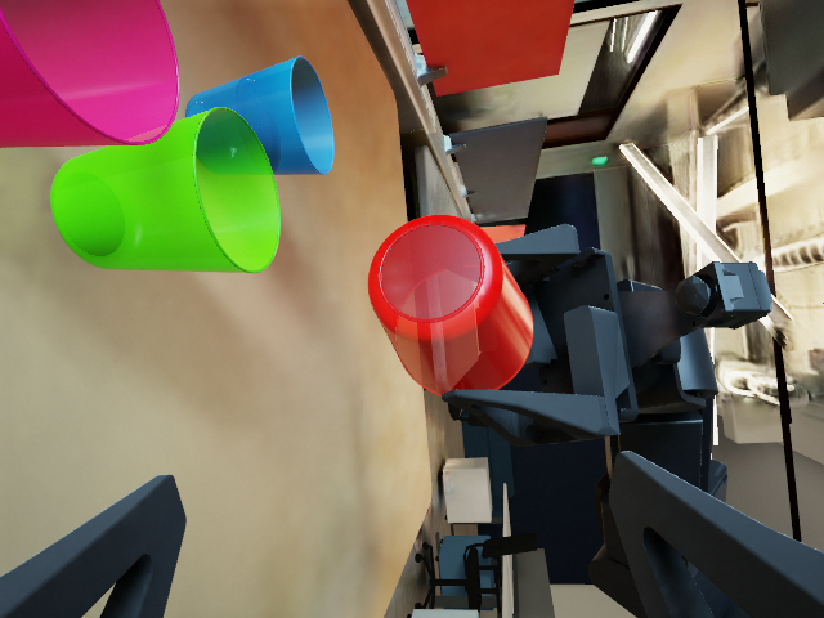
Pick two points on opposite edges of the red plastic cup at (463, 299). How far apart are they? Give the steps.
Actual size ≈ 5.9 cm
Edge pixels: (389, 339), (512, 274)
Size in the image = sqrt((512 - 389)^2 + (339 - 274)^2) = 139 px
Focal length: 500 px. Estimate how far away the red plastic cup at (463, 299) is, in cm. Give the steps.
Distance = focal length * actual size / size in the image = 500 * 5.9 / 139 = 21.2 cm
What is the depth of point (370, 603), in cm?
62.9
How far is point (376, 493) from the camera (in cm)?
70.2
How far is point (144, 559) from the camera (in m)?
0.092
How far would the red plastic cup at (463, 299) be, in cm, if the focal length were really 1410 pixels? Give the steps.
Distance = focal length * actual size / size in the image = 1410 * 5.9 / 139 = 59.8 cm
